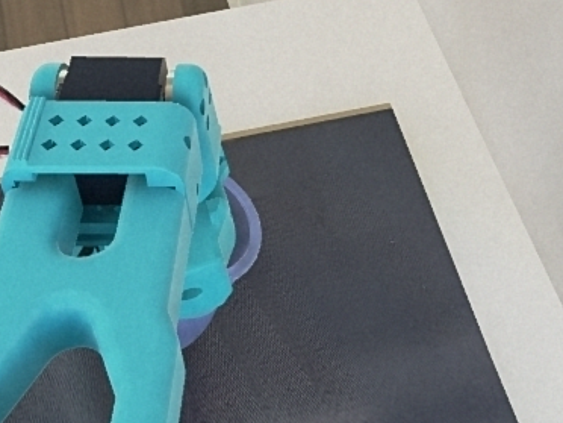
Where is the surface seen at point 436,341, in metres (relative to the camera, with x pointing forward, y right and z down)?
(0.558, 0.079, 0.066)

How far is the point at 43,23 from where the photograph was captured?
1.712m

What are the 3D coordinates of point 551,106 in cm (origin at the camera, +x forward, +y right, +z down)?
(50.9, 12.8, -4.9)

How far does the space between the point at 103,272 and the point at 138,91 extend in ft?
0.217

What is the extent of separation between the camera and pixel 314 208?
607 mm

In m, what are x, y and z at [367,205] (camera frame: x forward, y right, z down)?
(0.607, 0.047, -0.003)

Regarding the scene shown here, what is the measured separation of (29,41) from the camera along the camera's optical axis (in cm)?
169.2

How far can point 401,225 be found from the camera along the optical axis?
0.598 m

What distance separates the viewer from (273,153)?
630 mm

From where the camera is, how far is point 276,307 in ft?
1.886

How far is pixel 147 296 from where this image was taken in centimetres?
30.0

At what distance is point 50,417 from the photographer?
0.549 m

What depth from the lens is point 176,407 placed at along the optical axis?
293mm
